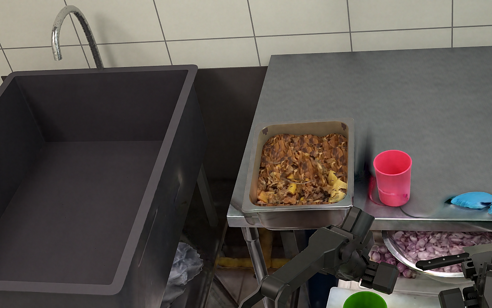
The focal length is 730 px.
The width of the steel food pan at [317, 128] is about 0.26 m.
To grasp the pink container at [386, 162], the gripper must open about 0.08 m.
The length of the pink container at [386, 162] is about 0.14 m.
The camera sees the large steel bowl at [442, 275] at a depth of 1.67 m.
